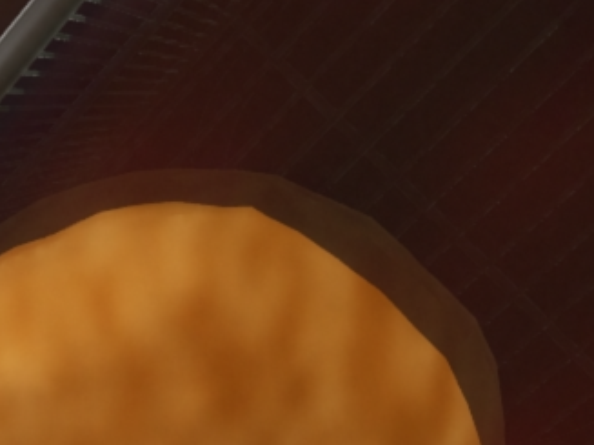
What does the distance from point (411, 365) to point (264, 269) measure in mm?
19

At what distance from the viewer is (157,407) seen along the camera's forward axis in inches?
3.20

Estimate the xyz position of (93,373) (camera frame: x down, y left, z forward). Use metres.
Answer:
(0.015, 0.020, 0.083)

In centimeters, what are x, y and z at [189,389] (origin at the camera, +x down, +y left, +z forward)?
(1.6, 1.0, 8.2)

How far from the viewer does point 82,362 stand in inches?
3.30

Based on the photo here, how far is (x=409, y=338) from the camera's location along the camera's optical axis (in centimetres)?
9.4

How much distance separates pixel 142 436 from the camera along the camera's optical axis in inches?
3.17

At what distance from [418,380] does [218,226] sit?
0.086 ft

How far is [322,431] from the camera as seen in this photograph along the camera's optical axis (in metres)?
0.084

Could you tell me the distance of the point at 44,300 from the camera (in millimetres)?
88

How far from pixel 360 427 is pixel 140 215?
0.032 metres

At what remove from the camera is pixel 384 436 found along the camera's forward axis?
8.8 centimetres

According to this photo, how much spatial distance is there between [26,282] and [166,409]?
0.022 metres

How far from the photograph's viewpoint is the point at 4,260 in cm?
9.5

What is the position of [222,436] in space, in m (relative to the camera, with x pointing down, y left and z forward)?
(0.020, 0.007, 0.081)

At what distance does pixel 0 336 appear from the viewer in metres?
0.088
